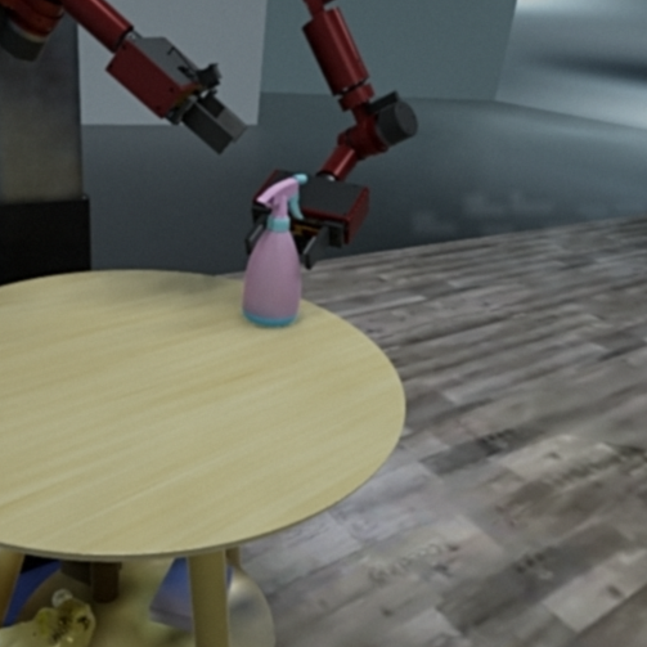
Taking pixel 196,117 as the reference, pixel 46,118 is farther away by 23 cm.
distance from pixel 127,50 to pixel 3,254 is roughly 48 cm
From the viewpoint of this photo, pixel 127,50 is 72 cm away.
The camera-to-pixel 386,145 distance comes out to 101 cm.
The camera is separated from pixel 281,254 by 85 cm.
